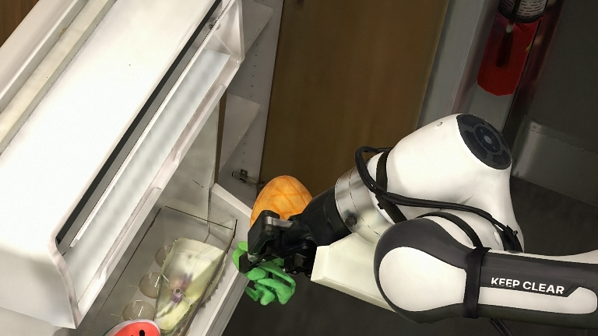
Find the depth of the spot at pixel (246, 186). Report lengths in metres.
~3.21 metres
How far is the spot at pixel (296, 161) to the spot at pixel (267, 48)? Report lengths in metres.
~0.33 metres
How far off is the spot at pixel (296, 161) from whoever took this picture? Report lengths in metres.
~3.08 metres
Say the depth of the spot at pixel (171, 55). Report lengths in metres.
~1.36 metres
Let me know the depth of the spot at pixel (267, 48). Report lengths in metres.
~2.87 metres
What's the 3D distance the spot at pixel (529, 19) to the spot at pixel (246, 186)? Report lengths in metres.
~0.80 metres
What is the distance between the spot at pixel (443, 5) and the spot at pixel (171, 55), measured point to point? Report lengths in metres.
~1.31 metres
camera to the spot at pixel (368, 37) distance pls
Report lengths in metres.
~2.73 metres
